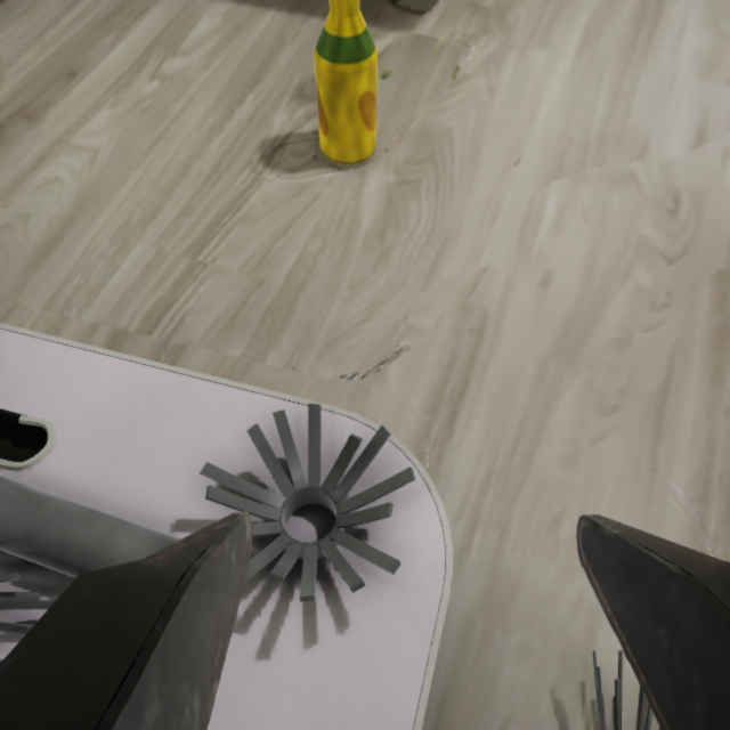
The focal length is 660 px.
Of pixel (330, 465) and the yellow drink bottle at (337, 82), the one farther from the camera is the yellow drink bottle at (337, 82).
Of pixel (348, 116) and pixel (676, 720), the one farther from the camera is pixel (348, 116).
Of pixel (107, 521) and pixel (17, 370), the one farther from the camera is pixel (17, 370).
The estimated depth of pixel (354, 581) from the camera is 0.19 m.
